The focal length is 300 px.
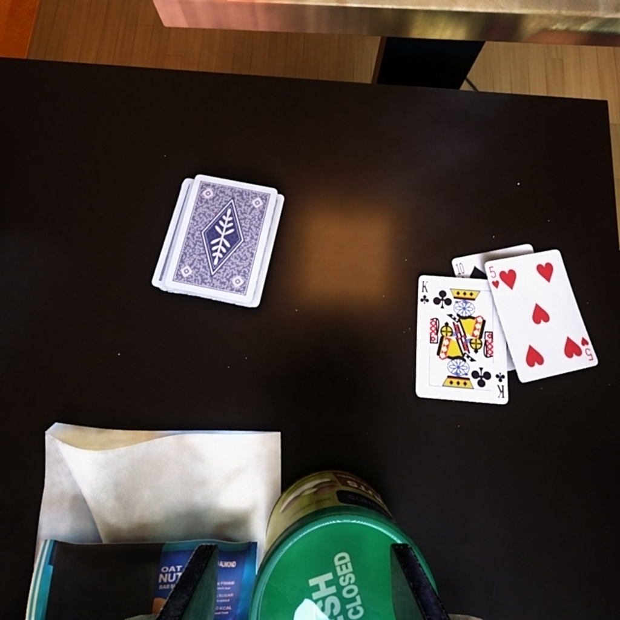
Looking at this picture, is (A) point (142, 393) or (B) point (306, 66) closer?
(A) point (142, 393)

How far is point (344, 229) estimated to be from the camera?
234 mm

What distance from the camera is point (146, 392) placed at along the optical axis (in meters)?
0.215

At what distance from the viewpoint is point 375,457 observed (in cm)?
20.8

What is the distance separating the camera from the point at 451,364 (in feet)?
0.706

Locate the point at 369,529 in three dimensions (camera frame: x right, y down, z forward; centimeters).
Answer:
(2.8, 10.4, 14.3)

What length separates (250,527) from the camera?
0.657ft

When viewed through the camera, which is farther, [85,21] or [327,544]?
[85,21]

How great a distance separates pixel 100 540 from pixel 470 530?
0.803 feet

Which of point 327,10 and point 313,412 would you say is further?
point 327,10

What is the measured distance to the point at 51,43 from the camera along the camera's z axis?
112.5 cm

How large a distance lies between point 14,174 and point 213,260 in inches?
7.36

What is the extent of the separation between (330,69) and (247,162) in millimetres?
1154

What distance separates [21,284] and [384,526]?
294 mm

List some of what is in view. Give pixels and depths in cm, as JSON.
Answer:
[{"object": "king face card", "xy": [459, 329], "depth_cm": 21.9}, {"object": "blue backed card", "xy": [203, 266], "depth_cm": 21.5}]

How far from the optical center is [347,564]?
14.0 cm

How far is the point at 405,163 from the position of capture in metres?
0.243

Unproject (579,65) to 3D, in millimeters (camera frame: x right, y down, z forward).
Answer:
(985, -894, 1102)
